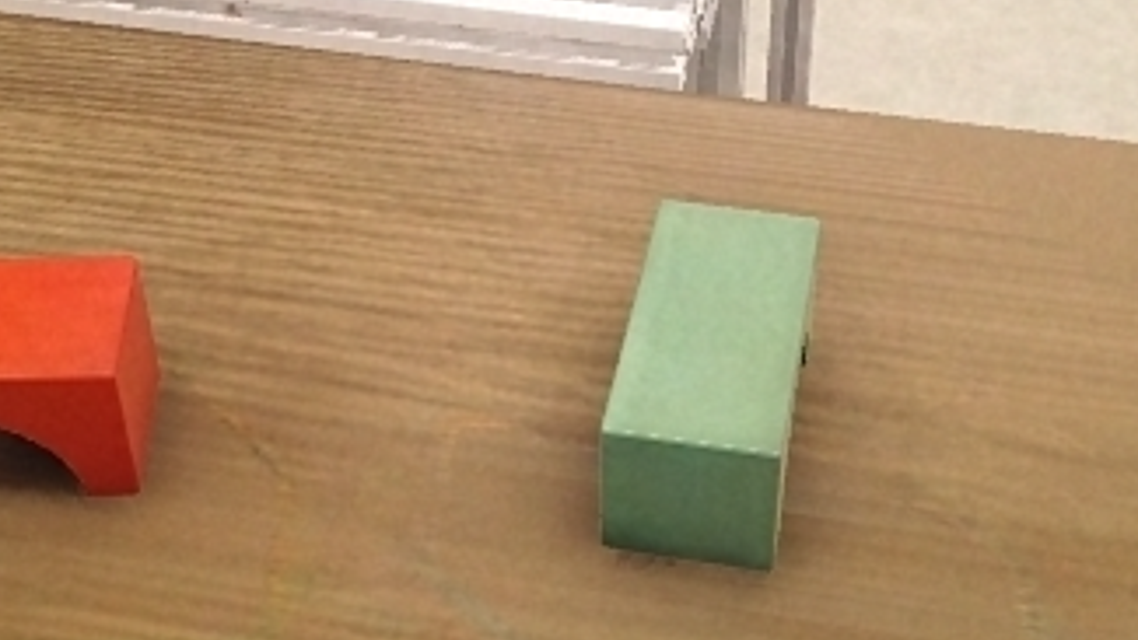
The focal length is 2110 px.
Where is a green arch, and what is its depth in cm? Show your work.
Pixel: (681, 372)
Opposite edges: (677, 559), (734, 210)
Span in pixels = √((734 − 677)² + (559 − 210)²) = 354 px
Actual span ≈ 6.5 cm
Depth = focal length × actual span ÷ span in pixels = 2110 × 6.5 ÷ 354 = 38.7 cm
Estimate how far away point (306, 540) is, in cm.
36.9
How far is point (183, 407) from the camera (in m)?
0.39
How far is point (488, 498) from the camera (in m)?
0.38
